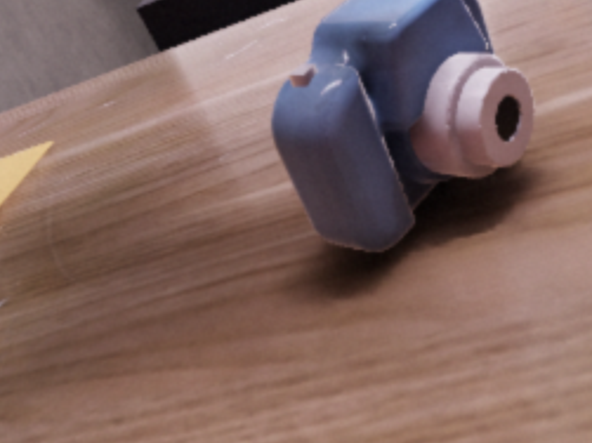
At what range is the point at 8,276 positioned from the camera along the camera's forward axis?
1.090ft

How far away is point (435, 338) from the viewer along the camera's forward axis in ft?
0.646

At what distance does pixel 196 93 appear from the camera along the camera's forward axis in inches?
16.45

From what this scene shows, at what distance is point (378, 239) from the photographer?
0.223 m

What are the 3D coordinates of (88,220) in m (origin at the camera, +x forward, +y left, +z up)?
(0.344, 0.084, 0.001)

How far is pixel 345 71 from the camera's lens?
0.209 meters

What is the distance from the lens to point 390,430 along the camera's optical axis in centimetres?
18.0

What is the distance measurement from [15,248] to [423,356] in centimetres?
21.7

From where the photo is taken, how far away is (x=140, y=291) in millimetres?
277

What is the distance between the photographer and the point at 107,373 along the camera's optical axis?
0.808ft

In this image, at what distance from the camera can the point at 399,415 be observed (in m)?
0.182

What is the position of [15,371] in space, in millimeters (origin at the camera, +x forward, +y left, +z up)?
(270, 88, -47)

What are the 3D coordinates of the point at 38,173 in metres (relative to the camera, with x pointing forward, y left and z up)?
(0.420, 0.127, 0.025)
